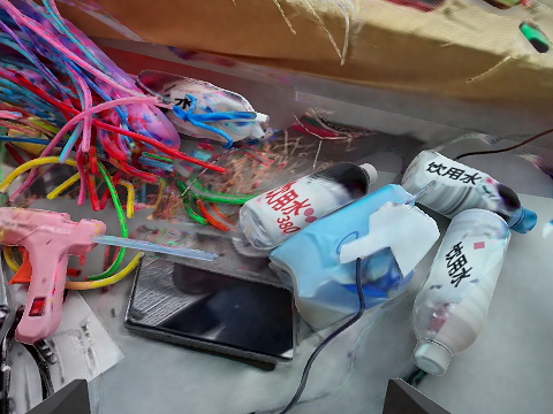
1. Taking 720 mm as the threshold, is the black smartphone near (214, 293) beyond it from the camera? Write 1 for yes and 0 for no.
0
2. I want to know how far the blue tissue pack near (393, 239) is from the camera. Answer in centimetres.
roughly 36.2 cm
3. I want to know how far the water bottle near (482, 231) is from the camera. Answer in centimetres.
roughly 41.9 cm
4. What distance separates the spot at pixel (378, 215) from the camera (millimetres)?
roughly 357 mm
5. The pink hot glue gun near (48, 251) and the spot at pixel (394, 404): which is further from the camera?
the pink hot glue gun near (48, 251)
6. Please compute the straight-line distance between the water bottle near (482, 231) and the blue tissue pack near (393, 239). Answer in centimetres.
roughly 12.2 cm
